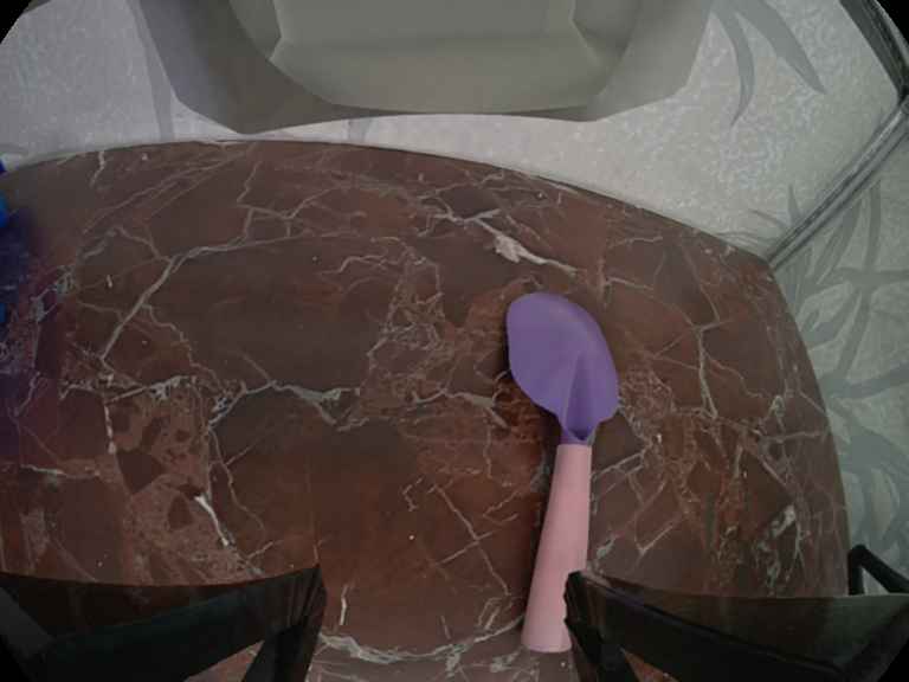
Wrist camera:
I can touch the purple utensil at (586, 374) with my fingertips by moving 7.2 cm to the right, 5.2 cm up and 10.9 cm forward.
Compared with the fingertips, point (524, 506) sits off to the side by 3.8 cm to the right.
Aligning the claw with point (662, 304) in the gripper's frame takes 17.5 cm to the right and 10.4 cm up.
Aligning the TCP with point (242, 528) requires a shift to the left.
